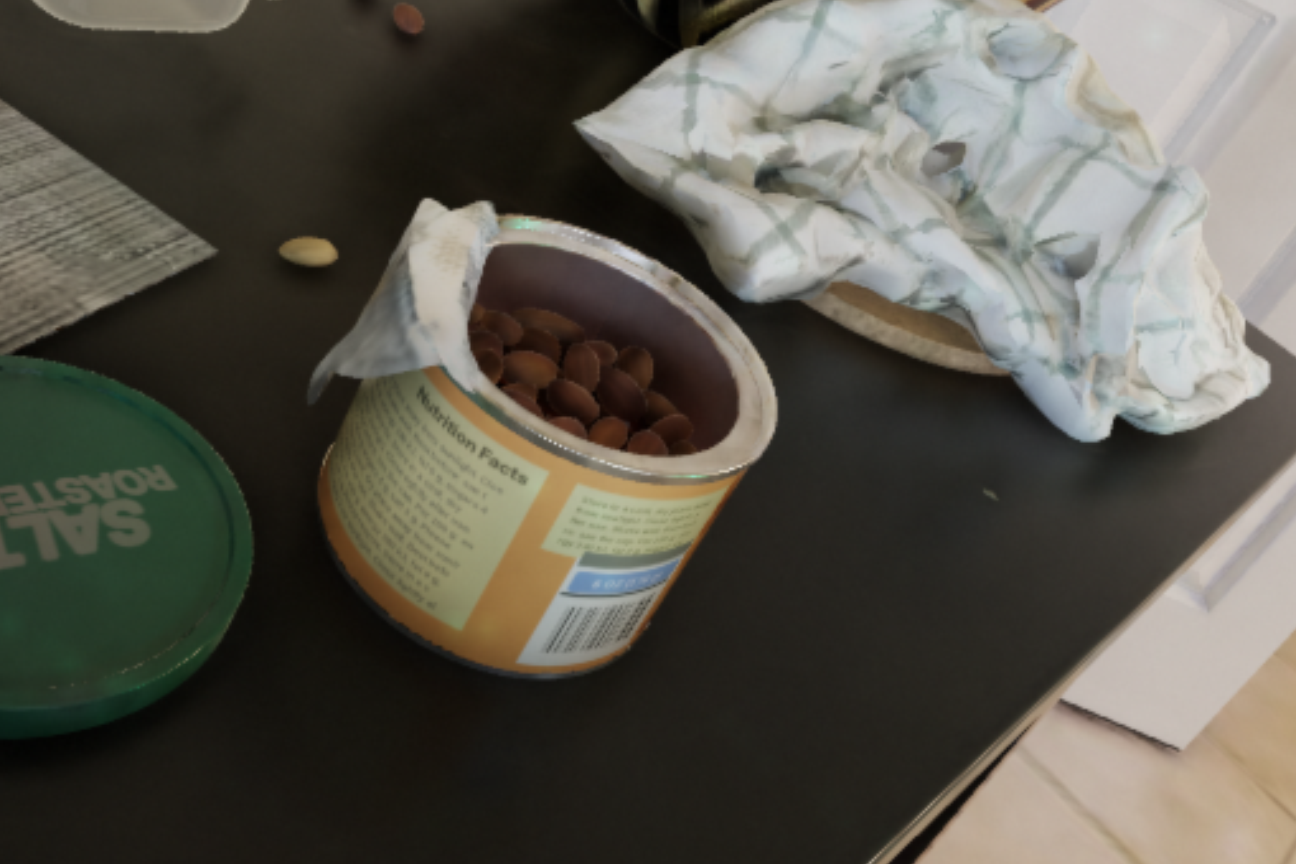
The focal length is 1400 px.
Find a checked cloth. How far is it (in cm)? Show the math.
Pixel: (1109, 293)
Endpoints: (754, 11), (1160, 434)
Span in the image = √((1160 - 754)² + (434 - 11)²) = 586 px
Physical span ≈ 21.1 cm
Distance from the camera = focal length · physical span / span in the image = 1400 · 21.1 / 586 = 50.4 cm
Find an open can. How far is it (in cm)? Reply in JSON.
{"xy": [486, 534], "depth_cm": 27.7}
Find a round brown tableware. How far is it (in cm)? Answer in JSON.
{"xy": [852, 301], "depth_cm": 49.7}
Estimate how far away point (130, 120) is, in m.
0.41
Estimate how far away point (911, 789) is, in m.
0.32
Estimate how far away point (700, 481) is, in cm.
27.7
